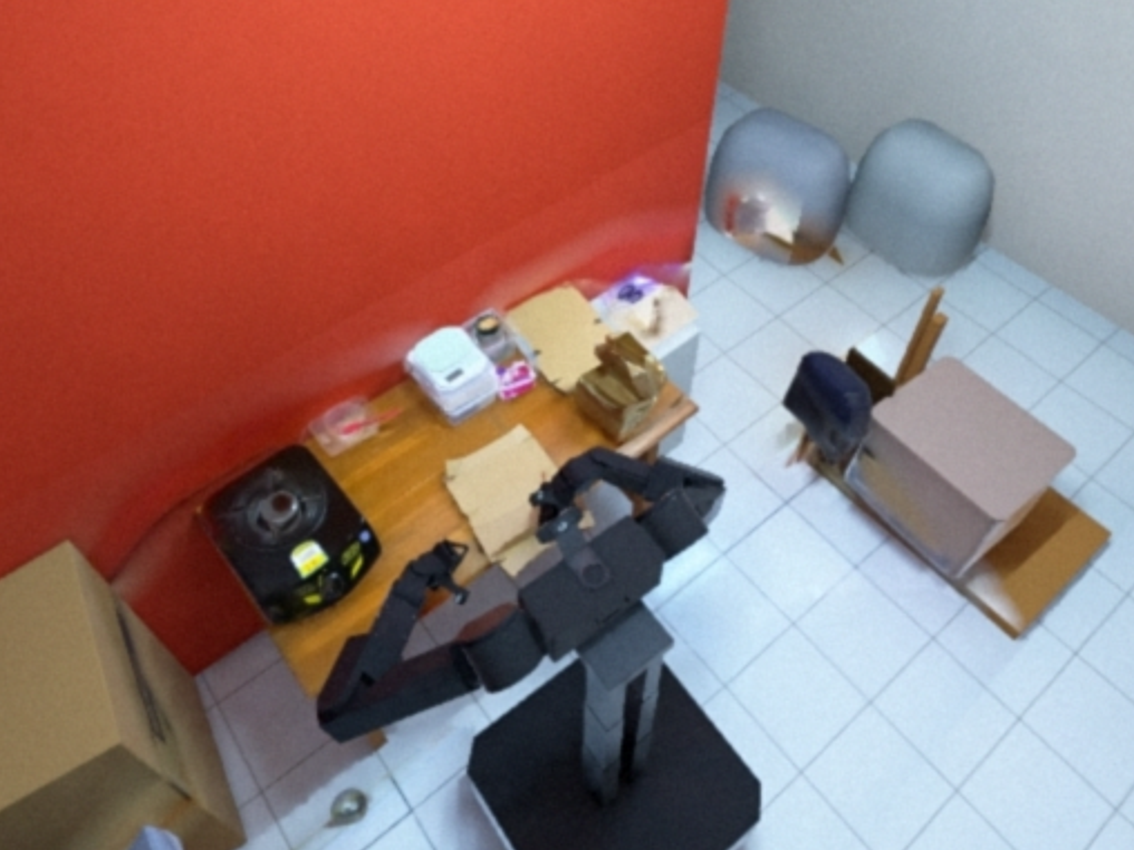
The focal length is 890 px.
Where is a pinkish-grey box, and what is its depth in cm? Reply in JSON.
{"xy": [960, 487], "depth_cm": 264.5}
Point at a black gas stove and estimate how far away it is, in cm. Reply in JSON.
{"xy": [318, 581], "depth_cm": 207.0}
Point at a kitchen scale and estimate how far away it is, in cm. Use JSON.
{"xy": [445, 353], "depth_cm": 242.4}
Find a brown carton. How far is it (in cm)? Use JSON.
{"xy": [43, 699], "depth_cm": 183.1}
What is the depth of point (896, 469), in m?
2.858
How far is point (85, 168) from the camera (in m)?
1.589
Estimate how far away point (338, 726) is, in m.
1.674
